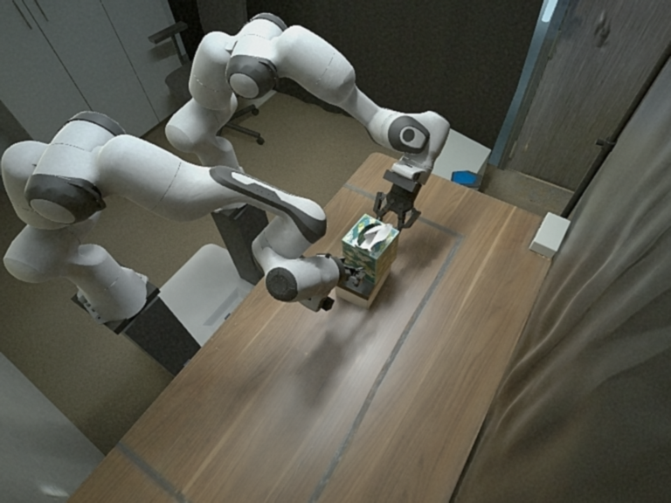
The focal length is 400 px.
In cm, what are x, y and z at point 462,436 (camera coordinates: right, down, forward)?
(30.8, 44.8, 97.7)

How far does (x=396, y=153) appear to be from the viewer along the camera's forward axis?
2859mm

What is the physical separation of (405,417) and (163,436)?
60.9 cm

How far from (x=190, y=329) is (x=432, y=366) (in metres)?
1.103

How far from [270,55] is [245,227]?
0.724 meters

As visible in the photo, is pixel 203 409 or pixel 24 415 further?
pixel 24 415

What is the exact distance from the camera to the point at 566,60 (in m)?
2.042

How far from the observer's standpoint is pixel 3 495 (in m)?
0.948

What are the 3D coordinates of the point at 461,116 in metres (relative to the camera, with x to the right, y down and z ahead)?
(0.798, -0.853, 2.548)

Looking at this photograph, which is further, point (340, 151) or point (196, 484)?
point (340, 151)

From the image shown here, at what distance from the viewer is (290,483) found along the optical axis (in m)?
0.938

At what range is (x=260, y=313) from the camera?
1199 mm

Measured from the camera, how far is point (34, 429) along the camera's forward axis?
1480 millimetres

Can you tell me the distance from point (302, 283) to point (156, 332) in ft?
2.506

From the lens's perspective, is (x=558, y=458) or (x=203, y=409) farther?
(x=203, y=409)

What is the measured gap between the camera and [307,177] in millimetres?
2768

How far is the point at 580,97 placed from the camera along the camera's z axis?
2127mm
